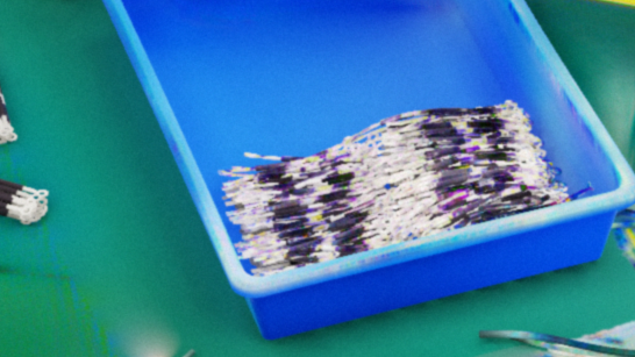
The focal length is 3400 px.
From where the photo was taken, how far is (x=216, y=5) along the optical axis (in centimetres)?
259.6

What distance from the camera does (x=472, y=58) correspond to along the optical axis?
253.4 cm

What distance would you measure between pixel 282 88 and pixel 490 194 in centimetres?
23.3

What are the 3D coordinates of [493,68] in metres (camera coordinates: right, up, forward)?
(0.130, 0.082, 2.511)

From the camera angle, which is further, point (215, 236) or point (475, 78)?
point (475, 78)

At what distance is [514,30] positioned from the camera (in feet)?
8.087

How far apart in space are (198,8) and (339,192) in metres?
0.273

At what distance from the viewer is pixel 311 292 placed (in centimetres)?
228.0

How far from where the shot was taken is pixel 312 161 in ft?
7.916

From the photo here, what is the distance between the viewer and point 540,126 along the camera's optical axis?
7.993 ft

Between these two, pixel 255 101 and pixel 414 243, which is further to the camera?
pixel 255 101

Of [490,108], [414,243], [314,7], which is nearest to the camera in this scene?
[414,243]

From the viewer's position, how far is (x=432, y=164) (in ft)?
7.789

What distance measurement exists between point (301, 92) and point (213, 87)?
0.066 meters

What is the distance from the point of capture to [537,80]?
7.980ft

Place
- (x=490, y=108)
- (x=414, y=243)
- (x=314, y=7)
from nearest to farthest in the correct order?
(x=414, y=243) → (x=490, y=108) → (x=314, y=7)

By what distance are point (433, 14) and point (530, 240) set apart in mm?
316

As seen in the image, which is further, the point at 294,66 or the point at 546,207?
the point at 294,66

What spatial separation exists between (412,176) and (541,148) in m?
0.118

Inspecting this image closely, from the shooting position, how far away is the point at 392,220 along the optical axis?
2344mm

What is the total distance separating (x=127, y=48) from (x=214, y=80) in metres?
0.100

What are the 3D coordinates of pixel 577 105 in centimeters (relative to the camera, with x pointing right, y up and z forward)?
(18.2, 5.1, 237.4)

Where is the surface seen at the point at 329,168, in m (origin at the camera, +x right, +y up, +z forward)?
(0.009, 0.007, 2.410)
